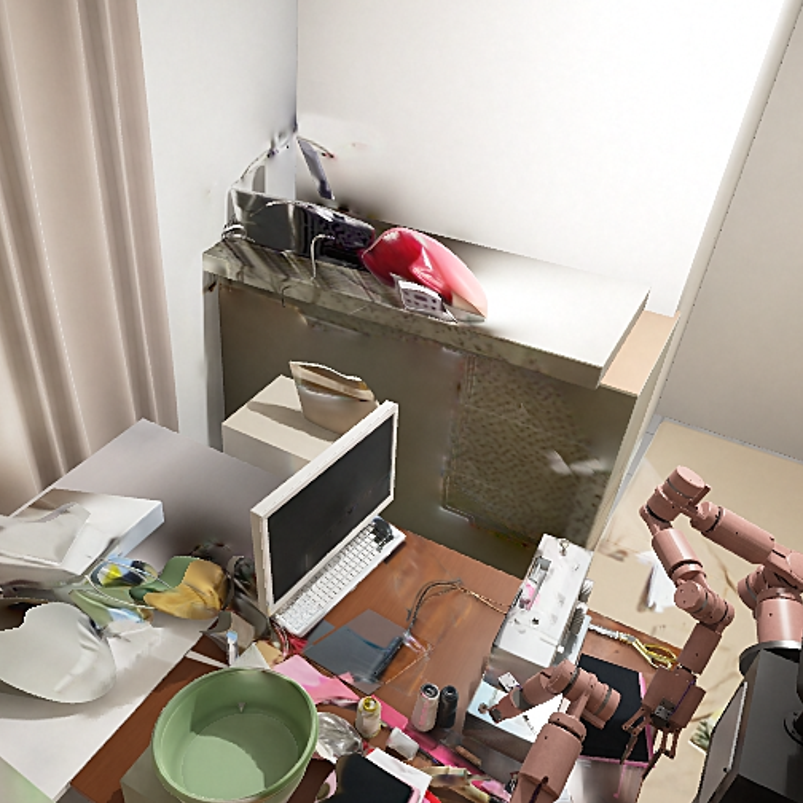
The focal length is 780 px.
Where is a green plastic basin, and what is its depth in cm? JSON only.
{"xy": [220, 784], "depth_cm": 147.5}
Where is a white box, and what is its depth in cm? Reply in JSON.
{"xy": [93, 531], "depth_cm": 206.3}
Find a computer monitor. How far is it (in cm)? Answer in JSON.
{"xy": [308, 531], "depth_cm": 185.0}
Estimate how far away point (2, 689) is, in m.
1.73
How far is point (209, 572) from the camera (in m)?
2.02
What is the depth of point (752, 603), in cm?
169.2
